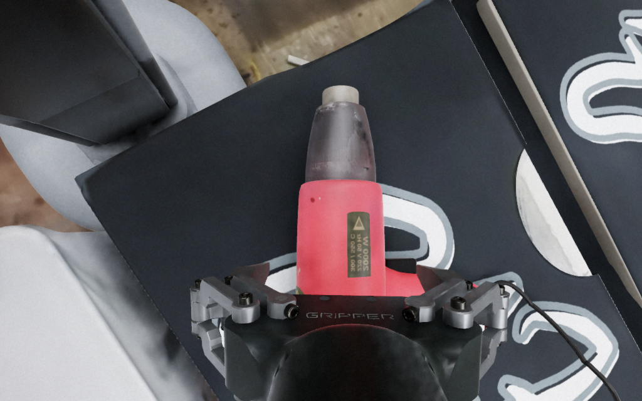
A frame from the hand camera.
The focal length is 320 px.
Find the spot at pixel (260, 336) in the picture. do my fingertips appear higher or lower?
higher

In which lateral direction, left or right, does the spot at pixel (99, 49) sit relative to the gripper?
left

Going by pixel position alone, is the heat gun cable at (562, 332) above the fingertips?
no

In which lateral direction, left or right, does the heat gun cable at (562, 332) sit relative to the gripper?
right

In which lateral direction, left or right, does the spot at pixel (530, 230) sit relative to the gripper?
right

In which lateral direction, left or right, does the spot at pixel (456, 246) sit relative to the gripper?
right

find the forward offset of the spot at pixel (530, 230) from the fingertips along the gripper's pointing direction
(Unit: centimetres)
14.0 centimetres

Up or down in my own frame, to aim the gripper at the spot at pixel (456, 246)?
down

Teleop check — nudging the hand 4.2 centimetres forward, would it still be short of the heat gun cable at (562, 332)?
yes

